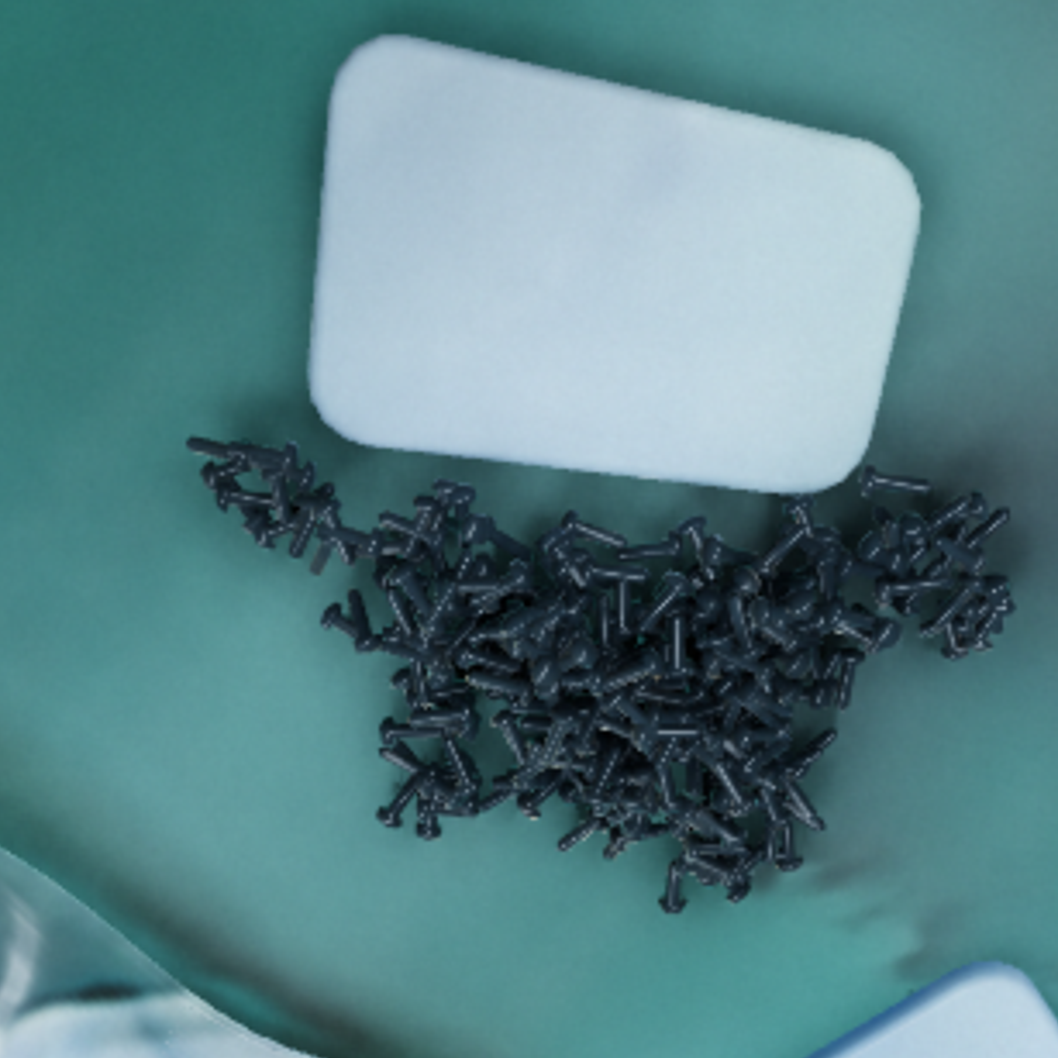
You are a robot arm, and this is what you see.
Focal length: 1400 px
longest side of the small white cover at [453, 174] - 2.7 inches
the small white cover at [453, 174] z-depth - 6.3 inches
gripper opening for the small white cover at [453, 174] - 1.7 inches
